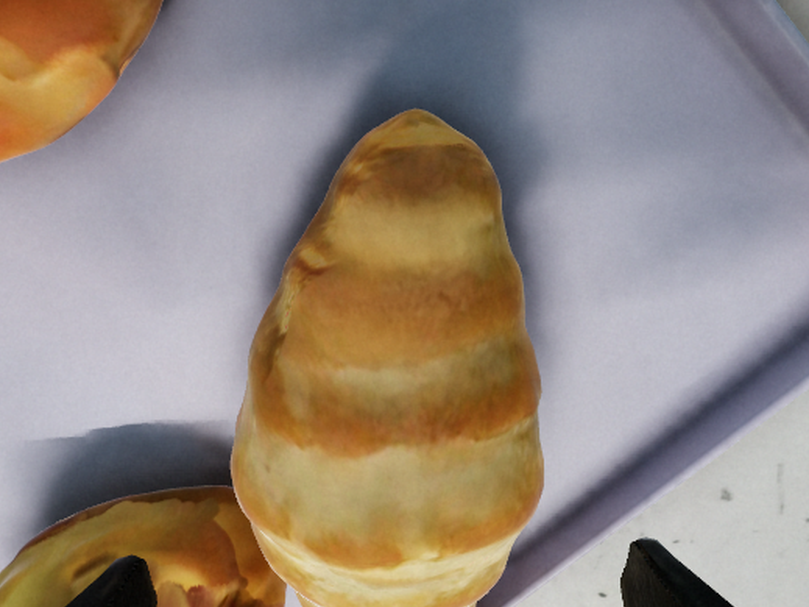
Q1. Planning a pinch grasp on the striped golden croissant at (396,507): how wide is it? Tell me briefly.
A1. The width of the striped golden croissant at (396,507) is 6.6 cm.

